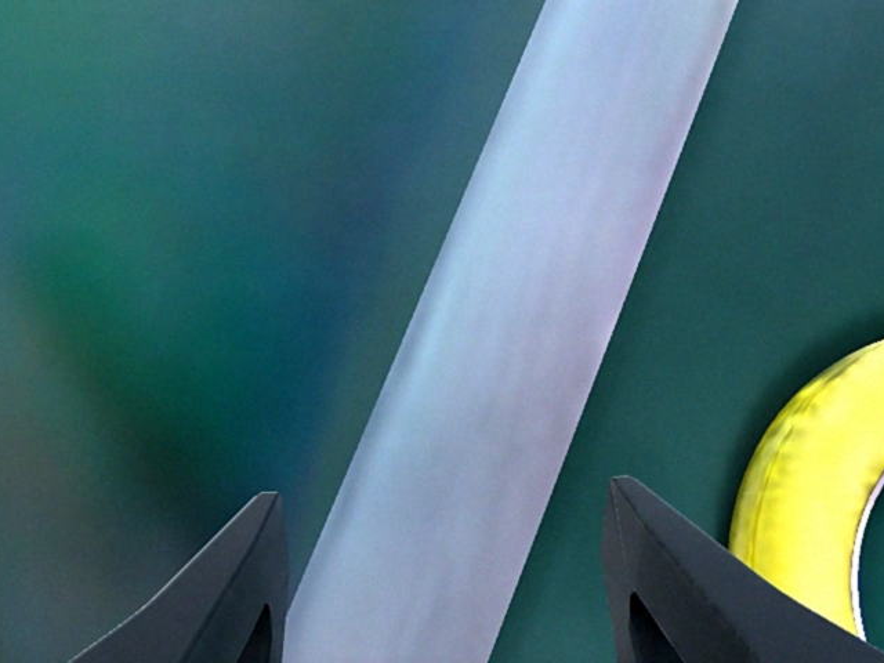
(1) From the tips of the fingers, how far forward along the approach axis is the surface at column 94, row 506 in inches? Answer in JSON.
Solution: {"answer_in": 1.6}
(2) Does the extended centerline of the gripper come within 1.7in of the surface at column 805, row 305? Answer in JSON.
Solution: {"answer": false}
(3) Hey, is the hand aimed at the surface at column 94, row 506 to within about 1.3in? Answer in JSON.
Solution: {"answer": false}
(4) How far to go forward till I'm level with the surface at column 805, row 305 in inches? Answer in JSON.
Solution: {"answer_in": 2.7}
